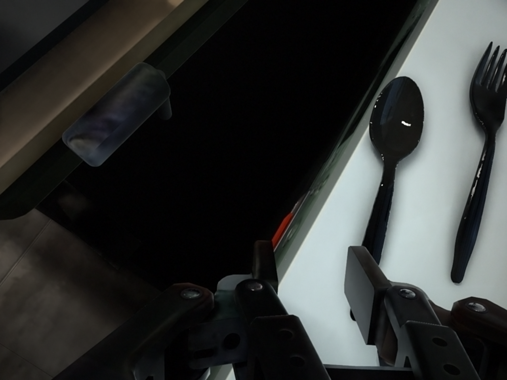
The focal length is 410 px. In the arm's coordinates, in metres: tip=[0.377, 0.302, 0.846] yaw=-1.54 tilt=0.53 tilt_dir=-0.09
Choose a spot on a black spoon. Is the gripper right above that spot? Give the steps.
Black spoon: at (401, 111)
Where the gripper would land: (215, 291)
Error right in the picture ≈ 0.067 m
Error up in the picture ≈ 0.093 m
Picture right, in the arm's axes = (cos(yaw), sin(yaw)) = (cos(-1.54), sin(-1.54)) = (0.031, -1.000)
Picture up, in the arm's axes = (-sin(yaw), cos(yaw)) = (1.000, 0.031)
Move = error right × picture right + error up × picture up = 0.067 × (0.031, -1.000) + 0.093 × (1.000, 0.031) = (0.095, -0.064) m
Goal = tip + move = (0.377, 0.302) + (0.095, -0.064) = (0.472, 0.238) m
Length of the move = √(0.095² + (-0.064)²) = 0.115 m
Lined up (within 0.02 m)? 0.115 ≥ 0.02, so no
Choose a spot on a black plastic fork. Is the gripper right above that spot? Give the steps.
Black plastic fork: at (490, 113)
Where the gripper would land: (215, 291)
Error right in the picture ≈ 0.122 m
Error up in the picture ≈ 0.095 m
Picture right, in the arm's axes = (cos(yaw), sin(yaw)) = (cos(-1.54), sin(-1.54)) = (0.031, -1.000)
Picture up, in the arm's axes = (-sin(yaw), cos(yaw)) = (1.000, 0.031)
Move = error right × picture right + error up × picture up = 0.122 × (0.031, -1.000) + 0.095 × (1.000, 0.031) = (0.099, -0.119) m
Goal = tip + move = (0.377, 0.302) + (0.099, -0.119) = (0.476, 0.183) m
Length of the move = √(0.099² + (-0.119)²) = 0.155 m
Lined up (within 0.02 m)? 0.155 ≥ 0.02, so no
